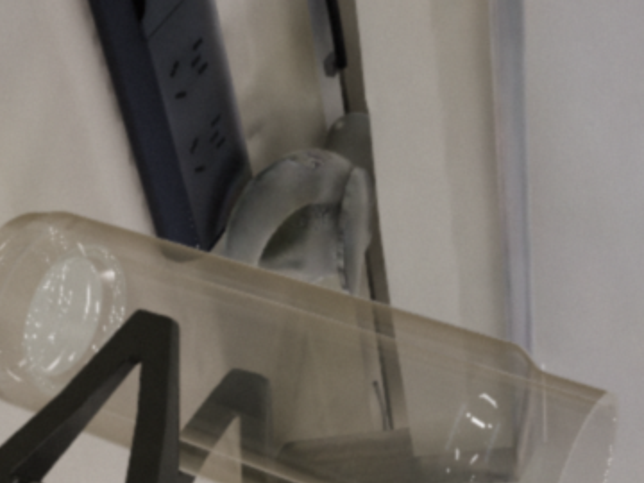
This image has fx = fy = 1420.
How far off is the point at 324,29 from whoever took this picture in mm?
739 millimetres from the camera.

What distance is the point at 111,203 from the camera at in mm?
Roughly 598 millimetres from the viewpoint.

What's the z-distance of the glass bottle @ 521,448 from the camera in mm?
Around 379 millimetres.

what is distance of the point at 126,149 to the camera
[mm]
About 598 millimetres from the camera.

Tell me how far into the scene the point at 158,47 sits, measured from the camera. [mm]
Depth: 569 millimetres.

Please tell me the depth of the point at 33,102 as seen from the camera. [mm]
The depth is 533 millimetres.

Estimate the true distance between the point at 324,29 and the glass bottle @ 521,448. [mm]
I'd say 398 millimetres.

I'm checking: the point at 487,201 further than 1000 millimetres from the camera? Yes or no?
no

